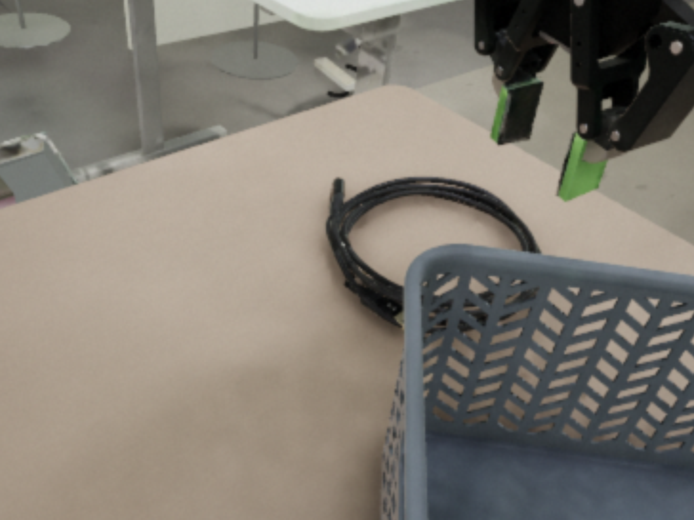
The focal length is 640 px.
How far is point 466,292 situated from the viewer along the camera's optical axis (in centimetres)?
29.3

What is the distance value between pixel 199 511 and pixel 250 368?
0.092m

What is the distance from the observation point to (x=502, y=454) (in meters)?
0.355

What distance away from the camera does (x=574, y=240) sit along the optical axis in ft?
1.707

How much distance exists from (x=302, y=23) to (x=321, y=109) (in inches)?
9.97

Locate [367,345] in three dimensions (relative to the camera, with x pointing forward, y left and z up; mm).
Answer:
(407, -13, -54)

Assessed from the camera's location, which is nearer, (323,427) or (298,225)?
(323,427)

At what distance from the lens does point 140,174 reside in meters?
0.517

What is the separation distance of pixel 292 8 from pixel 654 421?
684 mm

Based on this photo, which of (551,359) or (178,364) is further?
(178,364)

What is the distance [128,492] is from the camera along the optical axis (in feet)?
1.027

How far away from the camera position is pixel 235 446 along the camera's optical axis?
1.116ft

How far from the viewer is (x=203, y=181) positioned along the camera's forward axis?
519mm

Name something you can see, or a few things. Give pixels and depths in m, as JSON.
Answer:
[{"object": "blue-grey plastic basket", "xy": [492, 469], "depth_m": 0.347}, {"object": "black coiled cable", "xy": [386, 307], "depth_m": 0.421}]

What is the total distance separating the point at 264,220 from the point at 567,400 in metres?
0.258

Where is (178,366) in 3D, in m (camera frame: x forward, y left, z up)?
(0.375, 0.099, -0.063)

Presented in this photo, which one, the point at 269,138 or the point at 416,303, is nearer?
the point at 416,303

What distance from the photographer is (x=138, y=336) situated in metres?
0.389
